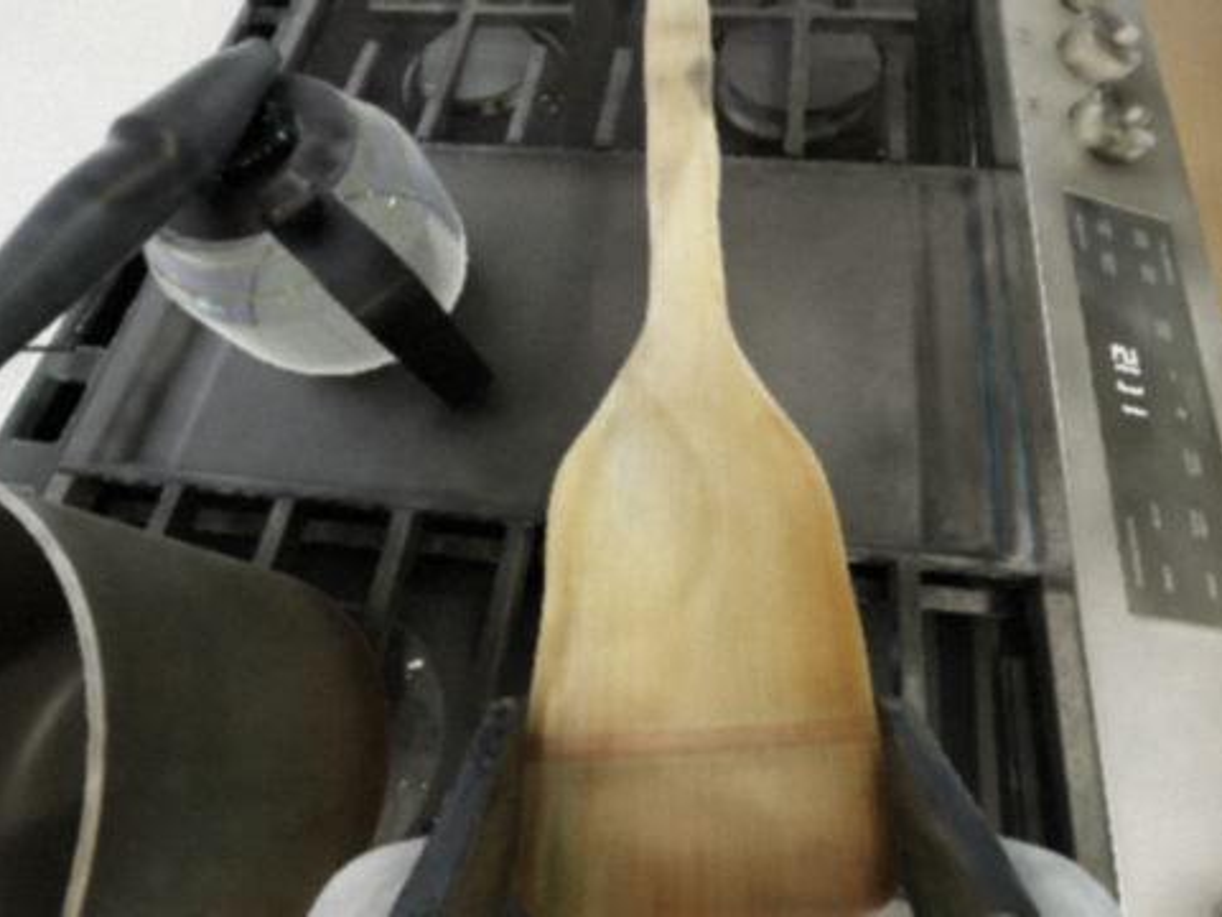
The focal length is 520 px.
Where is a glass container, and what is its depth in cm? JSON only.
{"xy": [288, 268], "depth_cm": 20.8}
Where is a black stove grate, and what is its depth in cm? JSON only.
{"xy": [434, 110], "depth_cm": 33.9}
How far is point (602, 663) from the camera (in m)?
0.096
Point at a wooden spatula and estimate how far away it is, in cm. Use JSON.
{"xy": [663, 739], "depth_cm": 8.9}
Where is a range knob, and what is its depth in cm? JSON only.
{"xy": [1101, 110], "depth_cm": 32.5}
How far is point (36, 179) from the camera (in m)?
0.386
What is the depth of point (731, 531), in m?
0.105
